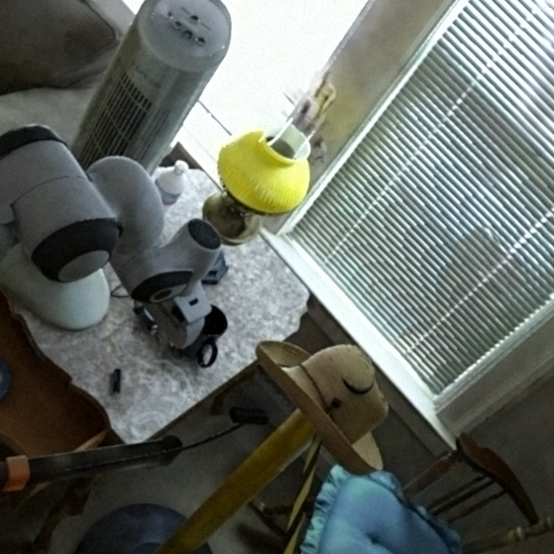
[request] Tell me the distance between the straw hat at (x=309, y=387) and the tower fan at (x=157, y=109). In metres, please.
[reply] 0.51
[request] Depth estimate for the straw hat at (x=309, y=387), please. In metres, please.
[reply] 1.50
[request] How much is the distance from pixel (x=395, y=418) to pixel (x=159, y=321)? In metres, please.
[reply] 0.87
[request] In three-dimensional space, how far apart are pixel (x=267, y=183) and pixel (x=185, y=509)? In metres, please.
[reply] 1.00
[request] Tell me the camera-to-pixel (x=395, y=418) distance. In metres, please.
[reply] 2.35
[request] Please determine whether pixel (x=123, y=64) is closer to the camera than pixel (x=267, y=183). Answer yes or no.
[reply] Yes.
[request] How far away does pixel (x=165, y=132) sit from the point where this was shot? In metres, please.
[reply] 1.48
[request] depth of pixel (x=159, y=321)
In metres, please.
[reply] 1.73
